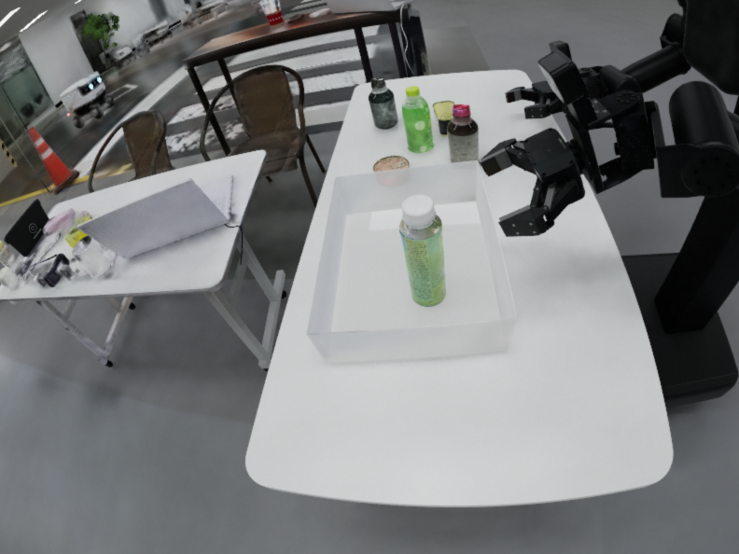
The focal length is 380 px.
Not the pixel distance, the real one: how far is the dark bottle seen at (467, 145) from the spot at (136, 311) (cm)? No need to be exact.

185

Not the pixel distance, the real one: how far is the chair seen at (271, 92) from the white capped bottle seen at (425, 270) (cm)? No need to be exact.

172

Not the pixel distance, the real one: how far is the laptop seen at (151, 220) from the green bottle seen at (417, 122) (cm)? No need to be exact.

69

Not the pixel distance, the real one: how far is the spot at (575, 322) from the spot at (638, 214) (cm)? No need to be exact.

154

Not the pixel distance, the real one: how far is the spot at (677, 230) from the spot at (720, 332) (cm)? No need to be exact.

76

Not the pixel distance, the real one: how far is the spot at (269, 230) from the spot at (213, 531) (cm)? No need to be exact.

148

